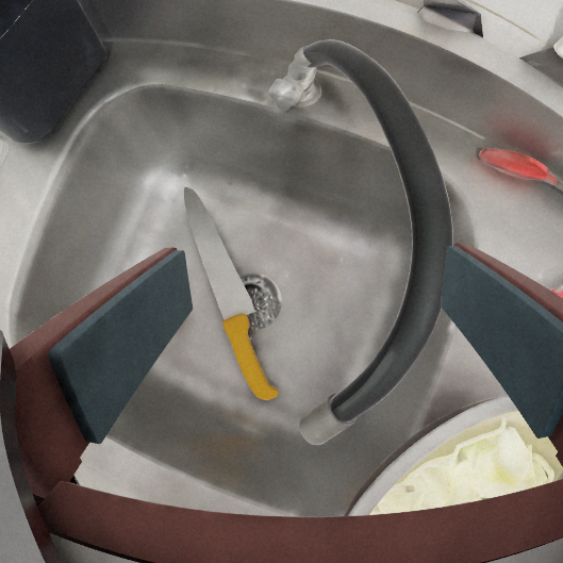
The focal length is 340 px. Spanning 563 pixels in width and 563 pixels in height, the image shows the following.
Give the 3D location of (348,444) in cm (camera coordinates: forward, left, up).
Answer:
(45.9, -9.9, -24.2)

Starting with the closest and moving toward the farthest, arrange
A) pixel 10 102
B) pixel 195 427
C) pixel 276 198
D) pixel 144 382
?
pixel 10 102 < pixel 195 427 < pixel 144 382 < pixel 276 198

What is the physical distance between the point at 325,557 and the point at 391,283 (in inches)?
21.97

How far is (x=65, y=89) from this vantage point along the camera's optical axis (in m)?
0.345

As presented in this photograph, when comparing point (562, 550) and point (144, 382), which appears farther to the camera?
point (144, 382)

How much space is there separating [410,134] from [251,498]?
0.368 meters

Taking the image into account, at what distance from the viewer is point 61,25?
262mm

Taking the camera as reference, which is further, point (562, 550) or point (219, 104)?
point (219, 104)

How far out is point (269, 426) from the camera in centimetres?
52.1

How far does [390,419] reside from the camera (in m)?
0.378

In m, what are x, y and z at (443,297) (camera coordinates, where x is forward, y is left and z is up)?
(0.095, -0.049, -0.004)

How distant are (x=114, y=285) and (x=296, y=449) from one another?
0.493 metres

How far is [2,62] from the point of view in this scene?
22.4 cm

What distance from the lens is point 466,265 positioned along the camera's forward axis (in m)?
0.078

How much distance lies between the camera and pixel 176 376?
1.794 ft

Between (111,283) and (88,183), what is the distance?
1.443ft

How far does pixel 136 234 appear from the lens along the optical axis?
56.7cm
